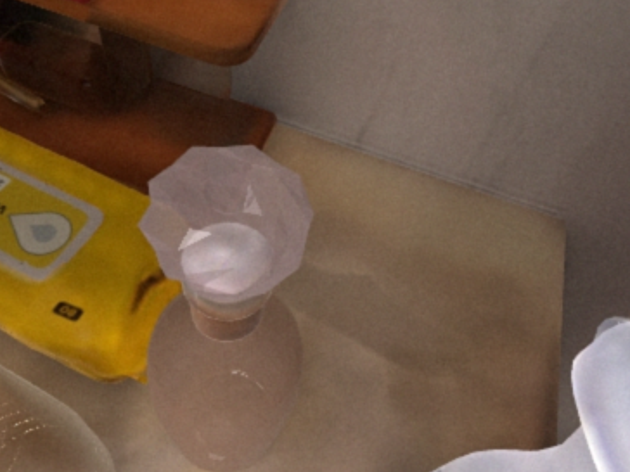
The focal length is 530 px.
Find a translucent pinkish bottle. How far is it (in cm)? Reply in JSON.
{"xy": [213, 379], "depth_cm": 20.6}
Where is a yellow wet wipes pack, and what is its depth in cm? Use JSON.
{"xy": [57, 268], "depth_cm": 30.9}
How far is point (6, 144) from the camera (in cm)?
34.7
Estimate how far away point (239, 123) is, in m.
0.458
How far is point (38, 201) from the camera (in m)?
0.328
